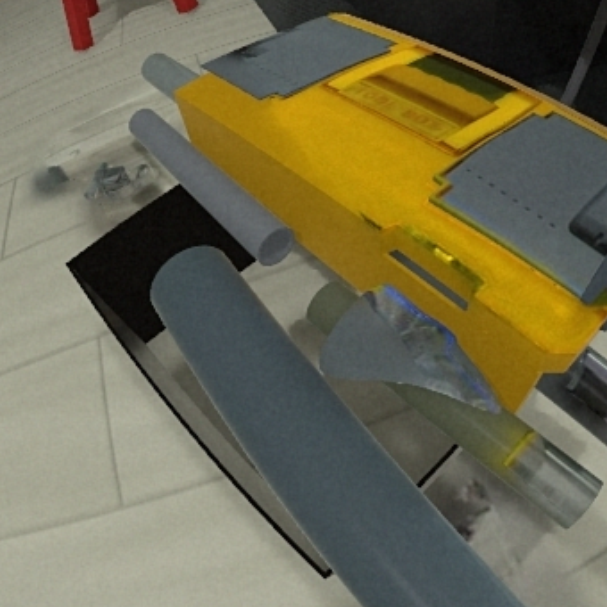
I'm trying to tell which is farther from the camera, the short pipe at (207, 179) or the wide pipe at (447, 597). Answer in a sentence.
The farther one is the short pipe.
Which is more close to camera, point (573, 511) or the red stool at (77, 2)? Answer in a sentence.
It looks like point (573, 511) is nearer.
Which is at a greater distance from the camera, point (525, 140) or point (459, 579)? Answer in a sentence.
Point (525, 140) is farther.
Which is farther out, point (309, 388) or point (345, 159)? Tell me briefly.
Looks like point (345, 159).
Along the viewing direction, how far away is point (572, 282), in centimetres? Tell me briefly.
Maybe 22.7 centimeters.
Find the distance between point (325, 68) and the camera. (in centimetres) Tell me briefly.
Somewhere near 37.0 centimeters.
